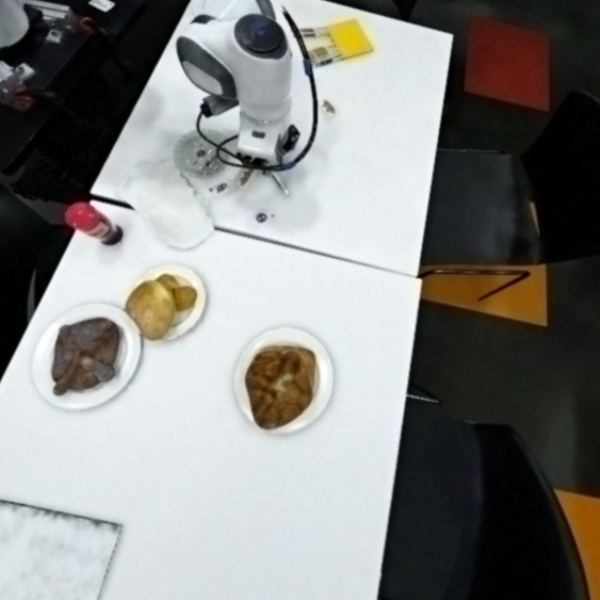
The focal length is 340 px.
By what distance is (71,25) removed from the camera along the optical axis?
75.4 cm

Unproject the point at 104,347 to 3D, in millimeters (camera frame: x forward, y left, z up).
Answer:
(685, 355, -69)

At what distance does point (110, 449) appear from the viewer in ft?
2.281

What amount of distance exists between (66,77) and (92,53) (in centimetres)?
9.0

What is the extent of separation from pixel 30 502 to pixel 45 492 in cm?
2.4

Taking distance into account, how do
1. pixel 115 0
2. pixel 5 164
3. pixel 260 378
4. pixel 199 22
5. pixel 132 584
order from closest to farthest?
pixel 199 22 < pixel 260 378 < pixel 132 584 < pixel 5 164 < pixel 115 0

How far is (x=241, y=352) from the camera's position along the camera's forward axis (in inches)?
28.26

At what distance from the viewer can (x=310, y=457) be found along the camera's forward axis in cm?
70.0

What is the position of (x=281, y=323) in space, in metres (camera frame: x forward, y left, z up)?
(0.726, 0.031, -0.030)

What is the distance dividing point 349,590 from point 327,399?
297 millimetres

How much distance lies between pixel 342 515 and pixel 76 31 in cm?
124.1

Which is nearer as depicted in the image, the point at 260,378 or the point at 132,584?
the point at 260,378

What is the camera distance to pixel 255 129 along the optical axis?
0.520m

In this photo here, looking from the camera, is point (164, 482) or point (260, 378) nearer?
point (260, 378)

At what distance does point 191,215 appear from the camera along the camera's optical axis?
0.740m

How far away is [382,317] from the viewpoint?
73.2cm

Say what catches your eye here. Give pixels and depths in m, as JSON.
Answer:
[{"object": "white paper napkin", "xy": [163, 210], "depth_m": 0.742}, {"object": "white plate", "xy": [129, 342], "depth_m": 0.707}, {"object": "dark brown bread", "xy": [79, 365], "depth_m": 0.668}, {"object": "golden bread roll", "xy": [150, 314], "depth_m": 0.647}, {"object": "large brown bread", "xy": [272, 390], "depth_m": 0.615}]

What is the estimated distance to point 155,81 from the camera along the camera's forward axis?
78.4 cm
